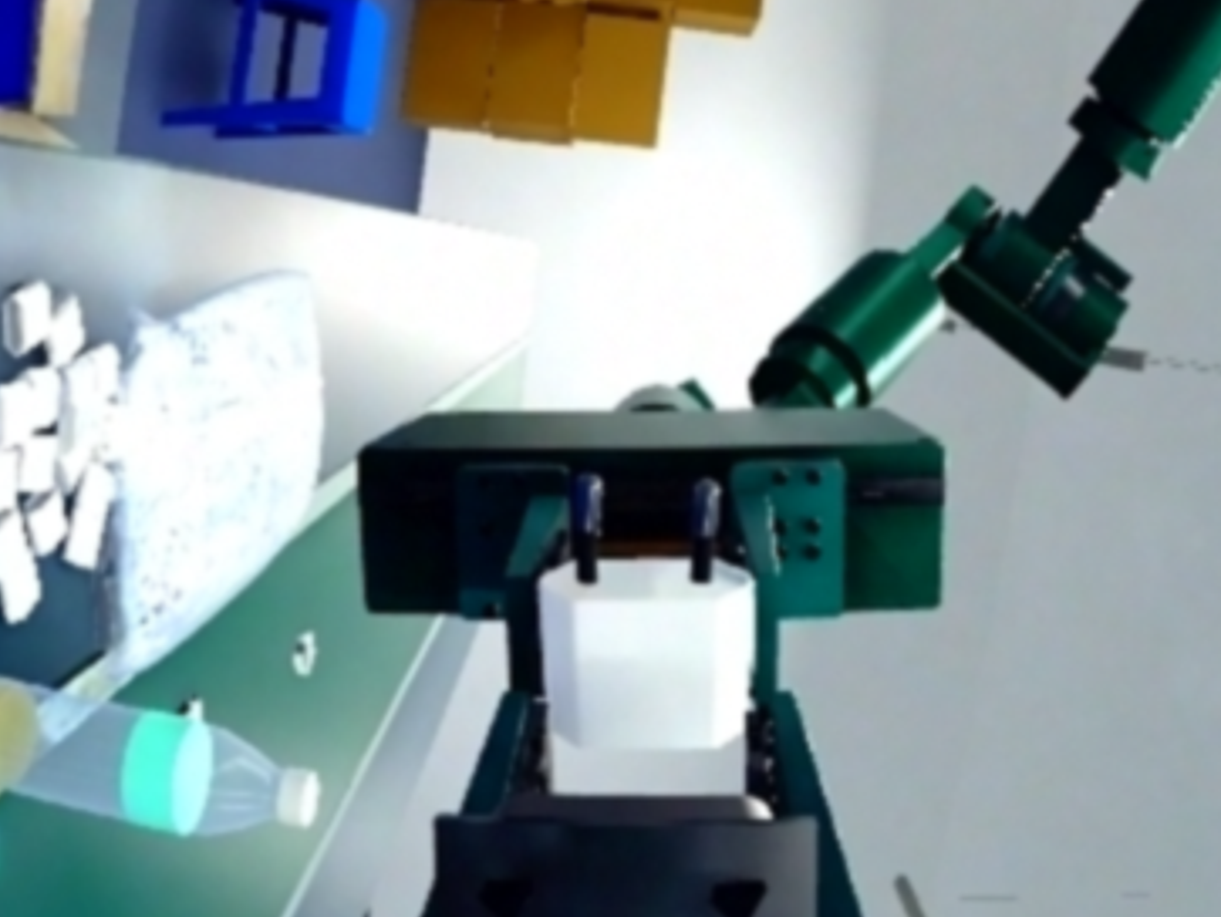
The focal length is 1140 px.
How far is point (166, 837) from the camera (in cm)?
83.8
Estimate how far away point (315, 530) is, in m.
1.298
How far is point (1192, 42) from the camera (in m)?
0.560
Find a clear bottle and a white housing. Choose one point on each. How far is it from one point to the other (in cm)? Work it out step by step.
Clear bottle: at (126, 760), depth ≈ 50.5 cm
White housing: at (605, 675), depth ≈ 18.4 cm
Offset in the image plane ≈ 30.1 cm
Depth offset = 50.5 − 18.4 = 32.1 cm
Straight-line distance = √(offset in the image plane² + depth offset²) = √(30.1² + 32.1²) = 44.0 cm
